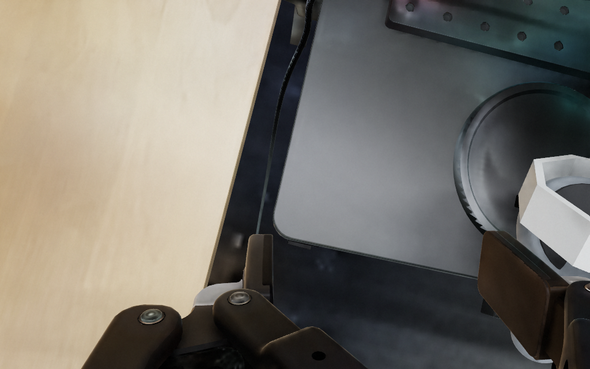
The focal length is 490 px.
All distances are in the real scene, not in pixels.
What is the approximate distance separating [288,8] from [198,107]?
0.85 metres

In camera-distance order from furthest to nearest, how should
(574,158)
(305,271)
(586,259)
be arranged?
(305,271) > (574,158) > (586,259)

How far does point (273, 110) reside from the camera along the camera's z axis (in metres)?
1.08

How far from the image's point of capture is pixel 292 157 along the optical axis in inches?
12.27

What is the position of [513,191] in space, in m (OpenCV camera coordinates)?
(0.139, 0.005, 0.315)

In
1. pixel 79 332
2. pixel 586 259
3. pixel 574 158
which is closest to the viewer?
pixel 586 259

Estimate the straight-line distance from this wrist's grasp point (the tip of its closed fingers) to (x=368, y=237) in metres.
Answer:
0.15

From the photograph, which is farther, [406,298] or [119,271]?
[406,298]

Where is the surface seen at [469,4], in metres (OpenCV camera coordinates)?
(0.114, -0.118, 0.324)

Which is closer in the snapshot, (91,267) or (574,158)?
(574,158)

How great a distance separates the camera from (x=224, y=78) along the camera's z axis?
32.6cm

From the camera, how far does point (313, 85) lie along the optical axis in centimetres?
31.9

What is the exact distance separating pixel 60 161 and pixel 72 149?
0.035 ft

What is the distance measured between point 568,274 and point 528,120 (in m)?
0.13

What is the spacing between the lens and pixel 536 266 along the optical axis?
0.13 m

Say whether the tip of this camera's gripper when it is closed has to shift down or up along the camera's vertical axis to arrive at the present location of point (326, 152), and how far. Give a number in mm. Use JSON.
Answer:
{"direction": "up", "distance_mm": 42}

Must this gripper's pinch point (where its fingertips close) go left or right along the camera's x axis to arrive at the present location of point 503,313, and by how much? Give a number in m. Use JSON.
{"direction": "right", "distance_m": 0.035}

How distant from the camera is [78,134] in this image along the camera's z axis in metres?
0.31

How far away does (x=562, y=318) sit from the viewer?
0.391 feet

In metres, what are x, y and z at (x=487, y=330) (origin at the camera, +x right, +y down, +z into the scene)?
(0.414, 0.313, 1.063)

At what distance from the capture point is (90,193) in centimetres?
31.1

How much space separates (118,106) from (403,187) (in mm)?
190

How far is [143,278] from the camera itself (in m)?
0.31

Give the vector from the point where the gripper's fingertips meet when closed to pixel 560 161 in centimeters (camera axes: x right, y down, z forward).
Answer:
(10.5, -3.3, 8.3)

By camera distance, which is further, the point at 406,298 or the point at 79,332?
the point at 406,298

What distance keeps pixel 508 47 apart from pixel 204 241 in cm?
23.3
